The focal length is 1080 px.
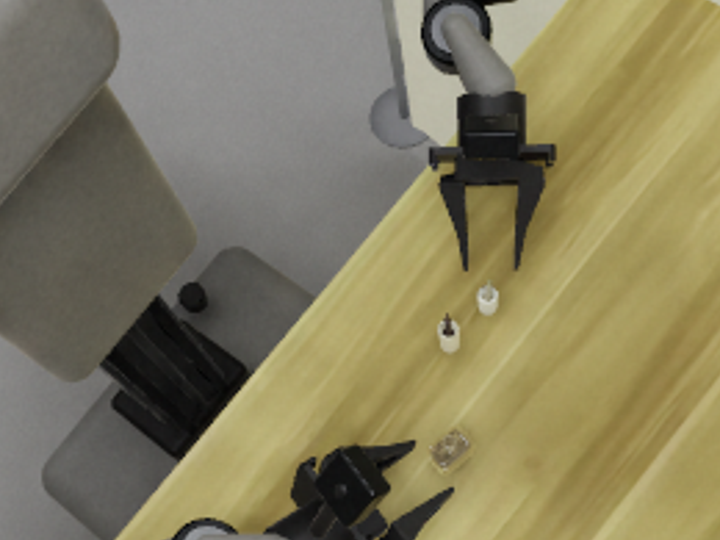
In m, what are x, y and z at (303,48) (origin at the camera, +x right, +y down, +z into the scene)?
(-0.104, -0.399, 1.956)

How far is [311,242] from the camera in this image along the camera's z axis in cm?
181.2

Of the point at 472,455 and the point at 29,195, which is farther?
the point at 472,455

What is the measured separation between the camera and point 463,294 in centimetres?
96.1

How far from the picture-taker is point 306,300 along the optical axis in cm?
157.3

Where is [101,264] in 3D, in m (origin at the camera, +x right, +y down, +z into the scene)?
(-0.186, -0.004, 0.760)

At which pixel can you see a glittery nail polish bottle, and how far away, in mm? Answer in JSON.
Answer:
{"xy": [450, 452], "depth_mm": 874}

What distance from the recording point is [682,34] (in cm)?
103.0

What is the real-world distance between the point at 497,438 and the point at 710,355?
0.185 m

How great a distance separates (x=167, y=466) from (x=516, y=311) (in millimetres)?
722

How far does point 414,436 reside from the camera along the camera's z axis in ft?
3.014

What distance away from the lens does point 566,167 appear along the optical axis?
995 mm

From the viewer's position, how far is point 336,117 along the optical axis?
1.895 m

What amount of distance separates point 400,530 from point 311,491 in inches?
2.94

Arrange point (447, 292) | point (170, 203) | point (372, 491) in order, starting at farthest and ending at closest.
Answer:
1. point (447, 292)
2. point (170, 203)
3. point (372, 491)

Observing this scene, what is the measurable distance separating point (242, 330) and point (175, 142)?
1.648ft

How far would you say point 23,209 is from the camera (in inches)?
25.52

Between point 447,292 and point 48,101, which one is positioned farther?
point 447,292
